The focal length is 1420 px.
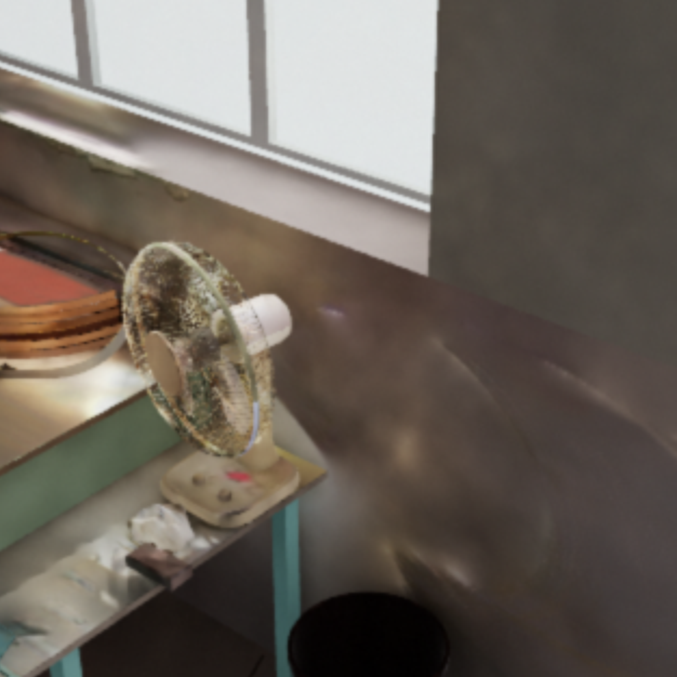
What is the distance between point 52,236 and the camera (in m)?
3.115

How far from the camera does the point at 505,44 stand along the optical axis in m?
2.231

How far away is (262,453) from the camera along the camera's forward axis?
286.4cm

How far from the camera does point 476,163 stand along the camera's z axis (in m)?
2.360

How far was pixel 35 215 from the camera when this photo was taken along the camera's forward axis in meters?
3.212

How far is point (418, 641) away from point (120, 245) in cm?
105.9

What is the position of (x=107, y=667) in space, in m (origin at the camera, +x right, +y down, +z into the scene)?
(-0.540, 0.768, 3.293)

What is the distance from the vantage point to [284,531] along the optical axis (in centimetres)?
300.1

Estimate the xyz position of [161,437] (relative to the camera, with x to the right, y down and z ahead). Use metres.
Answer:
(-0.372, 0.209, 2.967)

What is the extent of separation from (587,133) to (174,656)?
173.4cm

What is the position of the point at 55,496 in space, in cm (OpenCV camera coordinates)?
(-55.5, 31.0, 277.0)

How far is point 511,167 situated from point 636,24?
13.45 inches

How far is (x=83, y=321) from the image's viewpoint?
9.604ft

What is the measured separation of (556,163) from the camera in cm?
225.5

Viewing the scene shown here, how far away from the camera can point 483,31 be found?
2248mm
